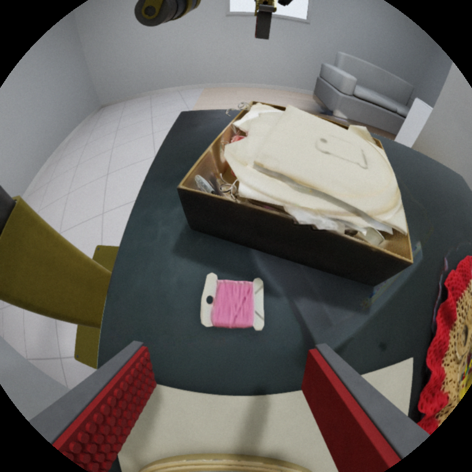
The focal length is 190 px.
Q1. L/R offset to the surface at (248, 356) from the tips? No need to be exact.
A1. Right by 1 centimetre.

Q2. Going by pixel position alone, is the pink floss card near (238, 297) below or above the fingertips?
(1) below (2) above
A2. 2

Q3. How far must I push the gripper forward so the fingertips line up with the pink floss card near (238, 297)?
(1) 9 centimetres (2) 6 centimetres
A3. 2

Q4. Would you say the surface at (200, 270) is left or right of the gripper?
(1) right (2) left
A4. 2

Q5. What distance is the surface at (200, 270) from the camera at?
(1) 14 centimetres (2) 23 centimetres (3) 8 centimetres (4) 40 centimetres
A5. 1

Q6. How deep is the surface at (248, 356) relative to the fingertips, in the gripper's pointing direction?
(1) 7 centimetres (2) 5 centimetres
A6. 2

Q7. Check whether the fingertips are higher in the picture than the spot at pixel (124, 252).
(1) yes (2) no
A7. 2

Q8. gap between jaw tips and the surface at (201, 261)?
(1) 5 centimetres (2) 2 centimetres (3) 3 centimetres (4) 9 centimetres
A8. 4

